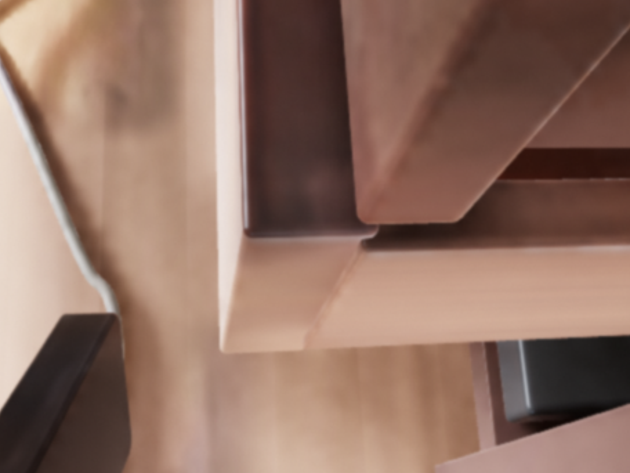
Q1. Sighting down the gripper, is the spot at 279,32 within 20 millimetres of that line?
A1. No

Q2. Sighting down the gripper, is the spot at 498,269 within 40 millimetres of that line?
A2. Yes

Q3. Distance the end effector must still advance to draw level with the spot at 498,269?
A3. Along the tool axis, the spot at 498,269 sits beyond the tool tip by 29 millimetres.

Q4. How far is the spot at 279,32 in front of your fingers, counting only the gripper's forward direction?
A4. The forward offset of the spot at 279,32 from the gripper's fingertips along the gripper's pointing direction is 33 millimetres.

